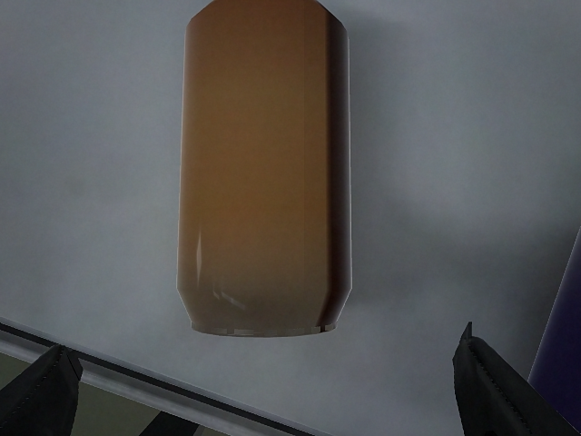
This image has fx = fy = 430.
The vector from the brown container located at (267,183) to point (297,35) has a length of 5.1 centimeters.
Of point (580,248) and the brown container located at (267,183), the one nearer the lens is the brown container located at (267,183).
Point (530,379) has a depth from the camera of 17.3 centimeters.
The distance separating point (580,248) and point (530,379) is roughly 5.6 centimeters.
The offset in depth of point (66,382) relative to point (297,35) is -4.3 centimeters.
